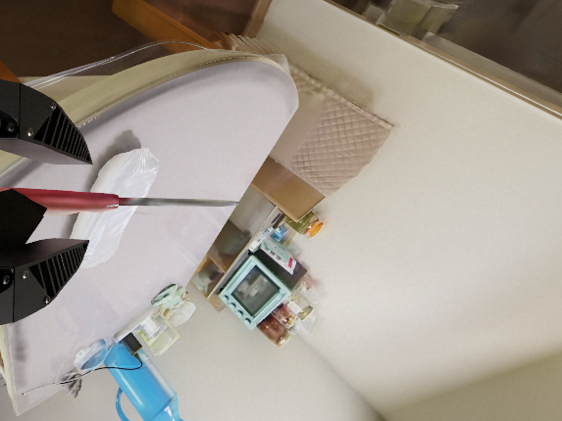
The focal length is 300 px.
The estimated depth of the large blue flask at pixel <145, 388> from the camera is 90.2 cm.
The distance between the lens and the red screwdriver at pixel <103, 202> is 16.4 cm.
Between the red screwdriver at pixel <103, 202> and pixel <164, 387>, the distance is 104.2 cm.
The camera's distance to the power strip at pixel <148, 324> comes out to 93.3 cm.
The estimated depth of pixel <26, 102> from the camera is 8.9 cm.
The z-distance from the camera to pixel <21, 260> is 9.6 cm.
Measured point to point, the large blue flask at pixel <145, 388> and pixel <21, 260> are 106.2 cm apart.
